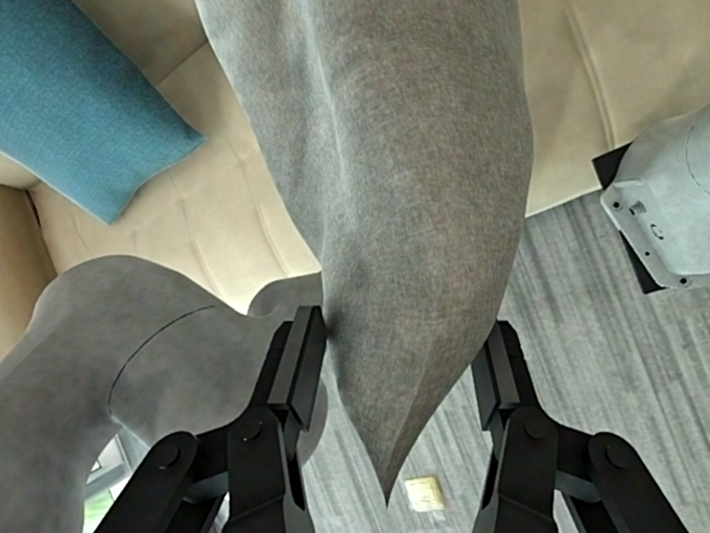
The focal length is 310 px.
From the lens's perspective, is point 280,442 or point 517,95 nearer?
point 280,442

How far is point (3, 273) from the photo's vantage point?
1.041 metres

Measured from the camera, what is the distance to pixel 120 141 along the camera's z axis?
26.38 inches

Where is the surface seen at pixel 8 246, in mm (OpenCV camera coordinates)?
(-921, -49, 1060)

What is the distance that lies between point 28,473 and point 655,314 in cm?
106.0

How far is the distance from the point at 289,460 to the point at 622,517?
0.273 feet

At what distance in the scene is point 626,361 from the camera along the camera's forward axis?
0.699 m

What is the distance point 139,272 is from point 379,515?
49.22 inches

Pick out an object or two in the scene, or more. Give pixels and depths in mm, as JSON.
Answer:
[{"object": "light grey cushion", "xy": [347, 128], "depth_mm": 110}]

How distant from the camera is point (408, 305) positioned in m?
0.087

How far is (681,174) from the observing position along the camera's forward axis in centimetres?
25.7

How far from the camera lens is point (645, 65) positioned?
1.219ft

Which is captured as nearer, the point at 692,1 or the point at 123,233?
the point at 692,1

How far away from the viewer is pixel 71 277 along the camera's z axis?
28.4cm

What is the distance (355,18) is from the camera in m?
0.110

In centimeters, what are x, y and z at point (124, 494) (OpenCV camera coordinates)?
(-4.8, 5.1, 7.8)

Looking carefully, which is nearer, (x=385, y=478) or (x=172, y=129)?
(x=385, y=478)

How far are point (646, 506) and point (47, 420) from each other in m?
0.297
